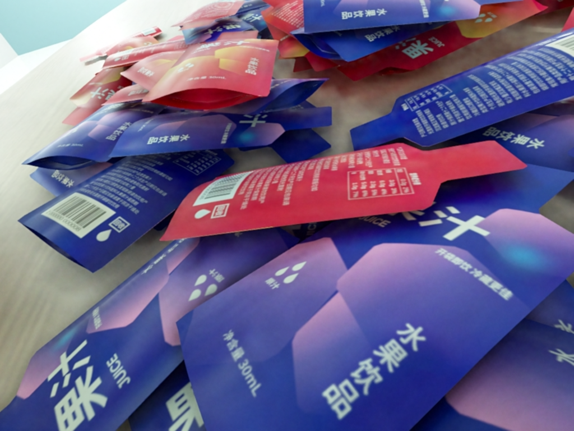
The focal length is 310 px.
A straight line from the red pouch at x=336, y=188 to the surface at x=195, y=140 would be 10.3 cm long.
The distance from the camera to the red pouch at x=336, y=188 is 11.6 cm.
By my estimate, the blue pouch at x=456, y=111 is 15.6 cm from the camera.
The surface at x=103, y=196 has a depth from the camera of 16.4 cm.
